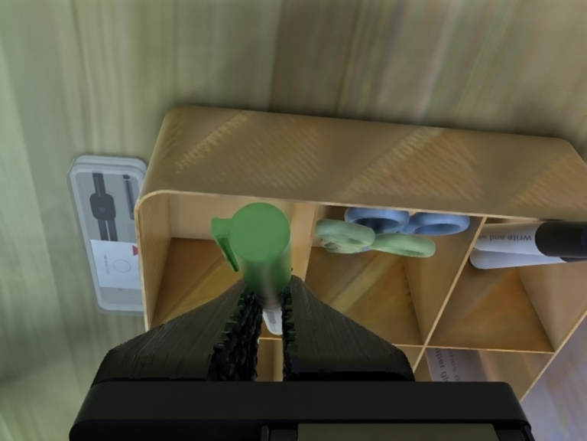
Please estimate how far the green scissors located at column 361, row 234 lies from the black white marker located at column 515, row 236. Around 0.088 m
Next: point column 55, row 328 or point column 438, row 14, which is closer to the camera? Point column 438, row 14
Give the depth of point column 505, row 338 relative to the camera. Around 0.343 m
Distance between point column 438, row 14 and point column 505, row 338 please Around 0.199 m
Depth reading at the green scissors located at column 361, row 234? Around 0.257 m
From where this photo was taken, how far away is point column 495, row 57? Around 0.293 m
